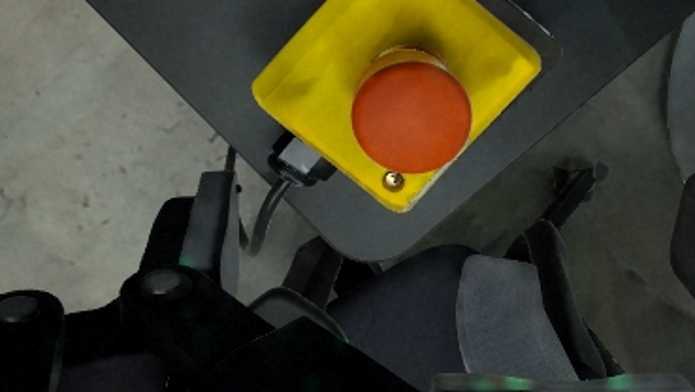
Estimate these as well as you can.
Looking at this photo, would you say point (486, 325) is nearer to the camera than the emergency stop button at (420, 97)? Format: JSON -> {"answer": false}
Looking at this photo, would you say point (353, 174) is nearer to the camera than point (70, 277)? Format: JSON -> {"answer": true}
Looking at this photo, would you say point (63, 108) is nearer to the camera than point (537, 389)? Format: JSON -> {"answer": false}
Looking at this photo, would you say point (80, 308) is nearer to the camera than point (211, 112)? Format: JSON -> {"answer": false}
